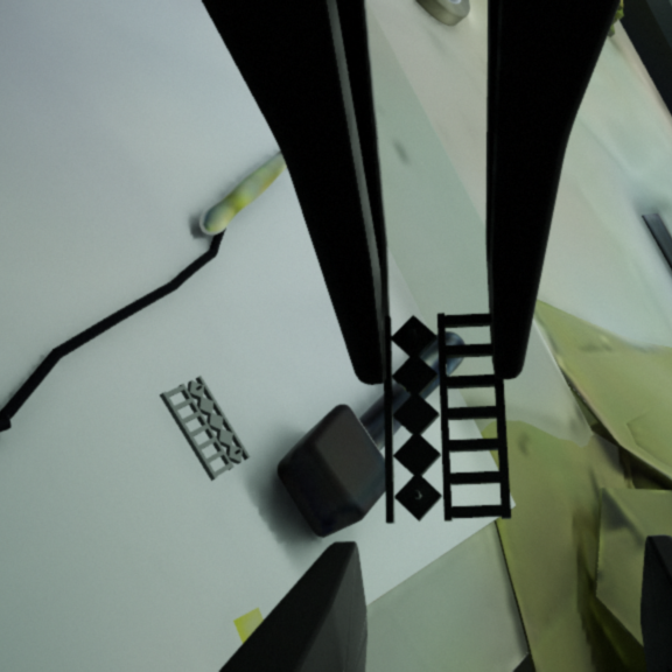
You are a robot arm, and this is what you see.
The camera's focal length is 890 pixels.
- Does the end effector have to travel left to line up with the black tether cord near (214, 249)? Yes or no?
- yes
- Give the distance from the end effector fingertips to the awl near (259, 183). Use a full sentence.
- The awl near (259, 183) lies roughly 23.7 centimeters from the fingertips.
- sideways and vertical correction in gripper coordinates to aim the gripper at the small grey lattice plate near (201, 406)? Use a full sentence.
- To center the small grey lattice plate near (201, 406) on the tool axis, the gripper moves 8.0 centimeters left and 6.6 centimeters down.
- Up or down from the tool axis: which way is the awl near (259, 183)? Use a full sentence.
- In the end effector's frame, pointing straight at the awl near (259, 183) requires the gripper to move down.
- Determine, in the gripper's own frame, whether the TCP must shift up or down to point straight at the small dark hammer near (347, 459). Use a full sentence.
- In the tool frame, the vertical direction toward the small dark hammer near (347, 459) is down.
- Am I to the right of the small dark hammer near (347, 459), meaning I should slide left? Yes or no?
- yes
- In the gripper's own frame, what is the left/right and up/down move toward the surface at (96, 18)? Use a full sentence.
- The alignment correction needed for the surface at (96, 18) in the end effector's frame is 13.2 centimeters left and 2.2 centimeters up.
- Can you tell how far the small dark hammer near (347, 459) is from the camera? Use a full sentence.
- The distance between the camera and the small dark hammer near (347, 459) comes out to 26.8 centimeters.
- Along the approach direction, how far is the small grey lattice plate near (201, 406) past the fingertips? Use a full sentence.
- Depth-wise, along the approach, the small grey lattice plate near (201, 406) lies in front of the fingers by 13.1 centimeters.
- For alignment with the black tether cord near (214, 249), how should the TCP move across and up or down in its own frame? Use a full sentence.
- The alignment correction needed for the black tether cord near (214, 249) in the tool frame is 8.7 centimeters left and 4.1 centimeters down.
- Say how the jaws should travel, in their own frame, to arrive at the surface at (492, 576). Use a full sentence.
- The TCP reaches the surface at (492, 576) after a tool-frame translation of 0.7 centimeters right, 16.4 centimeters down and 16.5 centimeters forward.
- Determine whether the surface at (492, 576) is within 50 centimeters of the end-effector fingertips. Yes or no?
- yes
